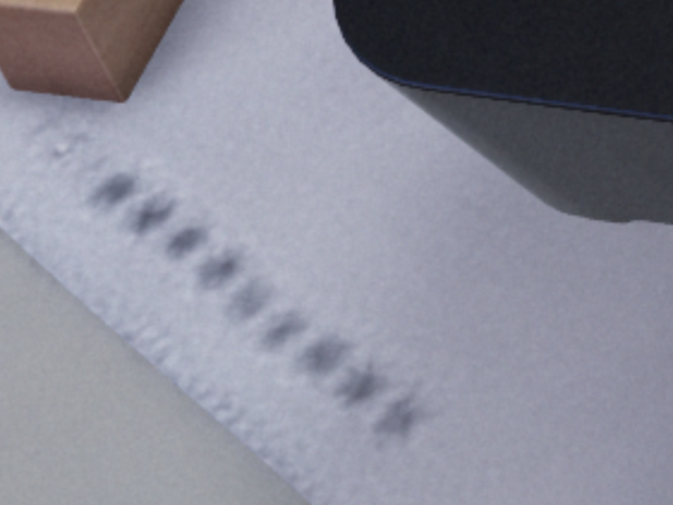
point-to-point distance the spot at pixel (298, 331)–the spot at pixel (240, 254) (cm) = 1.6
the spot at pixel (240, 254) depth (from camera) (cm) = 48.6
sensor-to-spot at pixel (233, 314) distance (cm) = 48.0
